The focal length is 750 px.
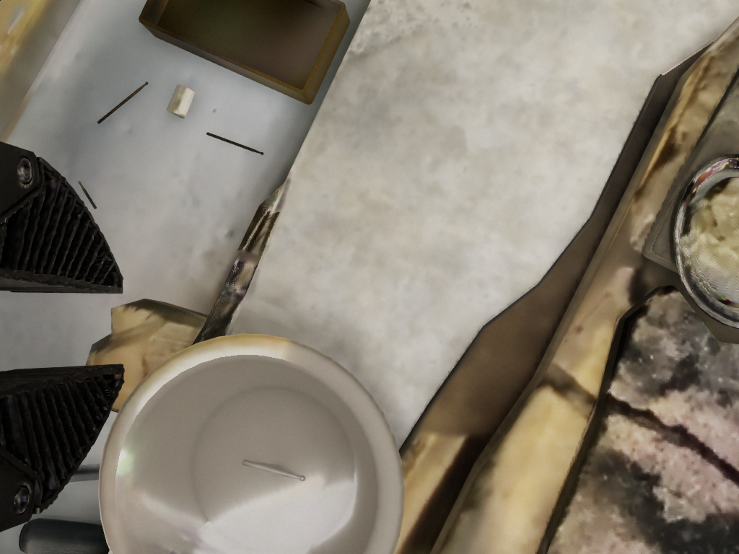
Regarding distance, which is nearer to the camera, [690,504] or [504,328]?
[690,504]

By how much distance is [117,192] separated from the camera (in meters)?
0.507

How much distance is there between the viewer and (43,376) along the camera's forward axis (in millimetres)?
165

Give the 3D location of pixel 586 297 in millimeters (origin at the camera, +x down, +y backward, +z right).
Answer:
(6, -225, 65)

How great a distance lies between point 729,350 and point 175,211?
380mm

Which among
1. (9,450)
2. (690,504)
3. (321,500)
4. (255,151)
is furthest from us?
(255,151)

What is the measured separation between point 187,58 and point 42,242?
38.3 centimetres

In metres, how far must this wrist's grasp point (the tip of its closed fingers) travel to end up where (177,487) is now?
0.072

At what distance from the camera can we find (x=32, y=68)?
1.661ft

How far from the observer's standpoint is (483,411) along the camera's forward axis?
25.0cm

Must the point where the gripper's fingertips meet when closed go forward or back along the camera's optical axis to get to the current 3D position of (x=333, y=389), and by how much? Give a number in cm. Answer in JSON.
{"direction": "forward", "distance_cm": 2.0}

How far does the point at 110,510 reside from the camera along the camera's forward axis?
0.216 meters

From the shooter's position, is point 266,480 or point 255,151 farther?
point 255,151

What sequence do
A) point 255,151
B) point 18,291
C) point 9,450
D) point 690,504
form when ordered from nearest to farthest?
point 9,450 → point 18,291 → point 690,504 → point 255,151

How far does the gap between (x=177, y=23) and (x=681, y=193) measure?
1.288 ft

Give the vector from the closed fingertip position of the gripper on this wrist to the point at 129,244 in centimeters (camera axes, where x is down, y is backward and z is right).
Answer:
(-3.6, -31.1, -8.6)

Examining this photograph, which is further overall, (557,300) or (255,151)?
(255,151)

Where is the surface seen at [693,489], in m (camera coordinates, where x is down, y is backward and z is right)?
(0.058, -0.205, 0.089)

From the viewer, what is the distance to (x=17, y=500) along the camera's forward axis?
142 mm

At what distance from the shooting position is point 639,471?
20.6 centimetres

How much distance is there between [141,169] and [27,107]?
0.094 m

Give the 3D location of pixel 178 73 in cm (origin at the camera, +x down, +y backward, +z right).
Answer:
(-13.8, -50.7, -12.9)

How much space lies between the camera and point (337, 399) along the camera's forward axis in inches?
8.51

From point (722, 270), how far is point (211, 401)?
0.156 meters

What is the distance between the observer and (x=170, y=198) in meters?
0.503

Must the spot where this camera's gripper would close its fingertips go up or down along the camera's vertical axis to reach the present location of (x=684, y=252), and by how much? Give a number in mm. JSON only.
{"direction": "up", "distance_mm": 20}

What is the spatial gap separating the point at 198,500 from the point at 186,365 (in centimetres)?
5.6
